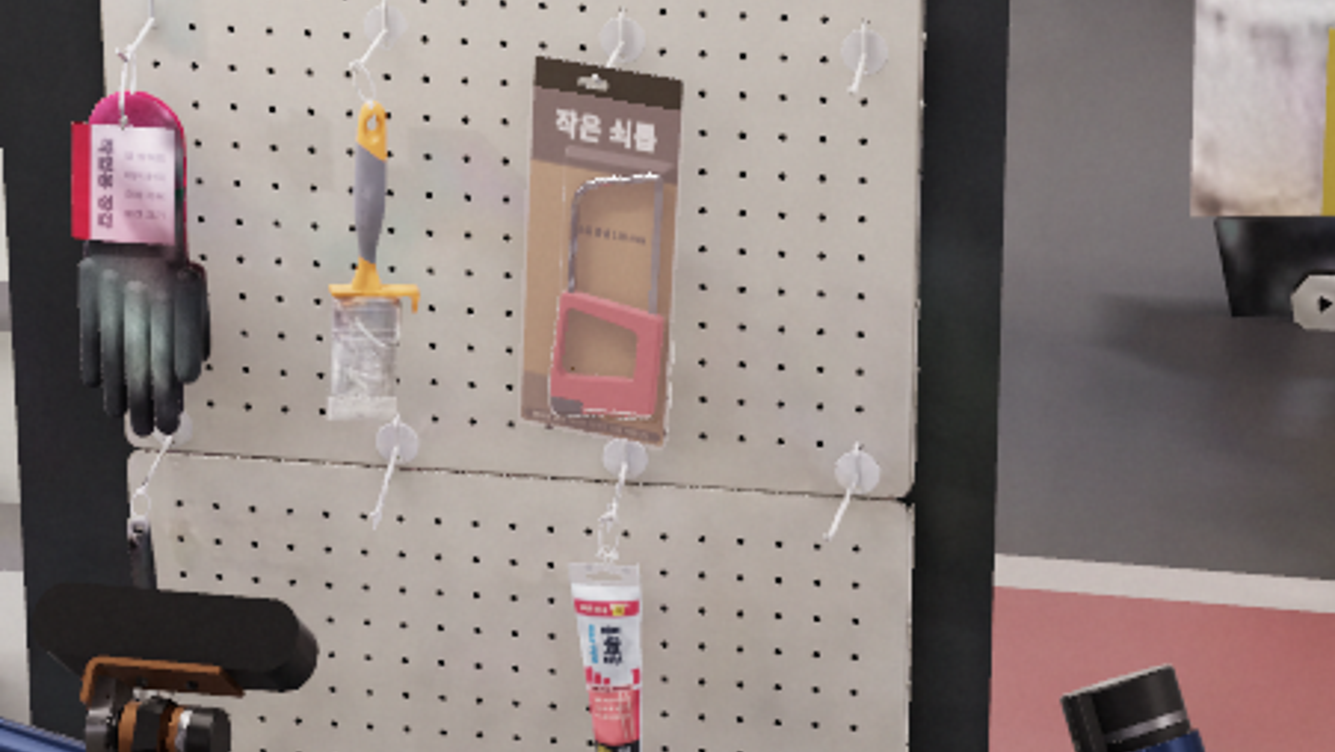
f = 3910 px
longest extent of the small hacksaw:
0.27 m
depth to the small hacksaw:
2.76 m
